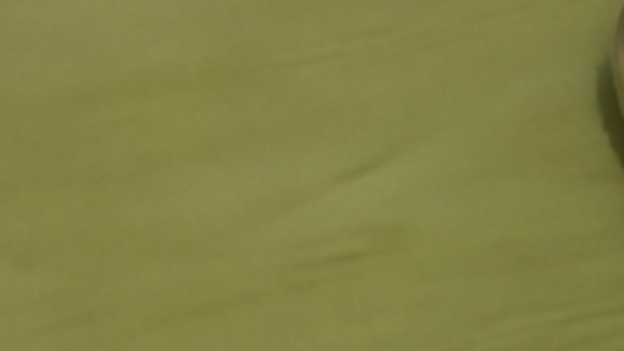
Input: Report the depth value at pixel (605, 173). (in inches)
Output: Somewhere near 15.8 in.
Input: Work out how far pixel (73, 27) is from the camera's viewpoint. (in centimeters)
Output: Depth: 43.4 cm.
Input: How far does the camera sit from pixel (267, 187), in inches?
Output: That's 15.9 in.
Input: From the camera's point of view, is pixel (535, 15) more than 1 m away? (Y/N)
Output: N
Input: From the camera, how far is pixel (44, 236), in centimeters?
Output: Looks like 39.7 cm.
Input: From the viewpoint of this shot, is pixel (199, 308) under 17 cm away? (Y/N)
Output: N
